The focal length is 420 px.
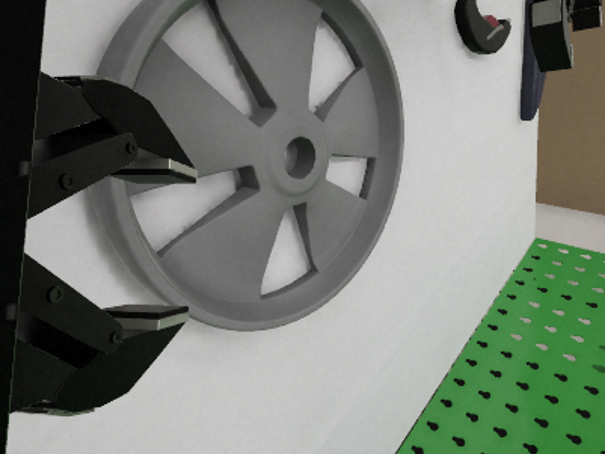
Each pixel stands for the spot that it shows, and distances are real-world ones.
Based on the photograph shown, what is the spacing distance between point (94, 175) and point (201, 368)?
11.33 inches

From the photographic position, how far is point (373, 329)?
543 millimetres

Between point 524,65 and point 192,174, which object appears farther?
point 524,65

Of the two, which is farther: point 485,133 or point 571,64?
point 485,133

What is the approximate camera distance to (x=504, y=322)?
0.81 metres

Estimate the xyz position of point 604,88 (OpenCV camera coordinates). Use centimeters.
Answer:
(104.0, -47.8, 129.2)

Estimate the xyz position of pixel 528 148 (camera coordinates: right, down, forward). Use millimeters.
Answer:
(473, -163, 808)

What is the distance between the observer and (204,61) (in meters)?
0.30

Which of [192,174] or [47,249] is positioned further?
[47,249]

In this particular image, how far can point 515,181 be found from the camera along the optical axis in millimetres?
794

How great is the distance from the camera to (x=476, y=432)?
657 millimetres

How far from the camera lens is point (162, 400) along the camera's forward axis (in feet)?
1.15

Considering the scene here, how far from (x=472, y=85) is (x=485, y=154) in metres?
0.13

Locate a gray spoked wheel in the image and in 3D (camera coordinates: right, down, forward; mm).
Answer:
(337, 231), at (37, 4, 420)

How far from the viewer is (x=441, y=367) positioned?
28.77 inches

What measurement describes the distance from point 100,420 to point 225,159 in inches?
7.95

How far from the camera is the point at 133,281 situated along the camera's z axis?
31.1 cm

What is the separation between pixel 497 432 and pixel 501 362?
0.13m
